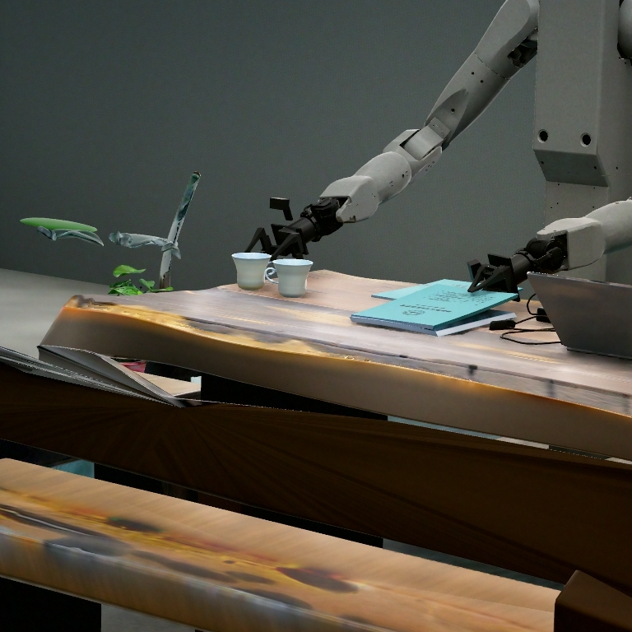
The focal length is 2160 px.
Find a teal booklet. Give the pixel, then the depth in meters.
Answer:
(434, 305), 4.422 meters

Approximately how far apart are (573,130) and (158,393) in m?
1.826

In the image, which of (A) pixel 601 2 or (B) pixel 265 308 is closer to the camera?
(B) pixel 265 308

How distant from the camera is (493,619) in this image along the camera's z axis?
337.5 cm

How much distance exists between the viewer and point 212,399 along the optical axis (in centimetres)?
441.4

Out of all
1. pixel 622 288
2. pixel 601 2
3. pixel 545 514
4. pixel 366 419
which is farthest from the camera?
pixel 601 2

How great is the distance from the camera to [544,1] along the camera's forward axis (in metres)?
5.010

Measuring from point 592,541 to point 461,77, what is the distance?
8.049 feet

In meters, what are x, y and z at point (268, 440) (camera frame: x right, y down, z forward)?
(-0.073, 0.192, 3.326)

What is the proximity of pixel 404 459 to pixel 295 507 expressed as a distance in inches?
9.20

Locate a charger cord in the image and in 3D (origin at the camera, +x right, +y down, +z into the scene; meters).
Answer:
(500,323), at (0.372, 0.016, 4.352)

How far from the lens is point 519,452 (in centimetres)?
302.8

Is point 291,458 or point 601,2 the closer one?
point 291,458

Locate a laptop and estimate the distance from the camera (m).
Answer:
[573,300], 3.988 m

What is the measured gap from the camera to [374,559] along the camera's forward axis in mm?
3686

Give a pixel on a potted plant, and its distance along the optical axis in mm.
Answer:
(123, 290), 5786 mm

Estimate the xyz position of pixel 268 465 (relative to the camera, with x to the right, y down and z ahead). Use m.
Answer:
(-0.073, 0.231, 3.333)

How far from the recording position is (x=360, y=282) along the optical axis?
4.916m

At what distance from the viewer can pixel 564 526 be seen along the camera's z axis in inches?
117.58

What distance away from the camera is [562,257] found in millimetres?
4593

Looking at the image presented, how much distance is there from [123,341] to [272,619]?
1.056 m

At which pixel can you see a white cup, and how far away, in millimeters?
[291, 278], 4678 millimeters
